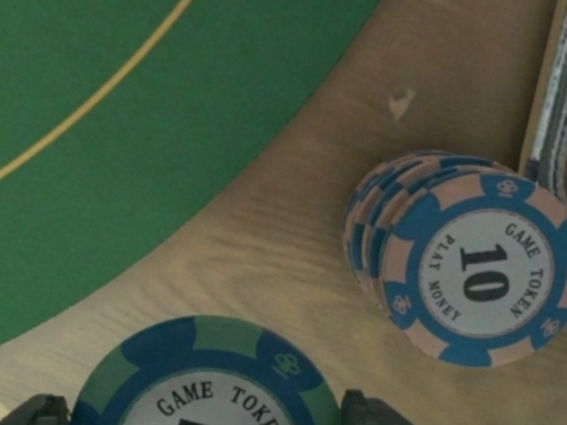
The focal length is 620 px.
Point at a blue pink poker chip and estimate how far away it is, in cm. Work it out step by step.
Position in the image: (512, 248)
Edges: (484, 173), (484, 366)
Span in pixels = 366 - 173 = 193 px
Real span ~ 4.0 cm
Distance = focal length * real span / span in pixels = 620 * 4.0 / 193 = 12.8 cm
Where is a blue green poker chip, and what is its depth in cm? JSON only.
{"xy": [187, 400], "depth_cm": 8.7}
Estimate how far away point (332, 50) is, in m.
0.145
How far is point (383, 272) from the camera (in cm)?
12.4
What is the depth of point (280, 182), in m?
0.154
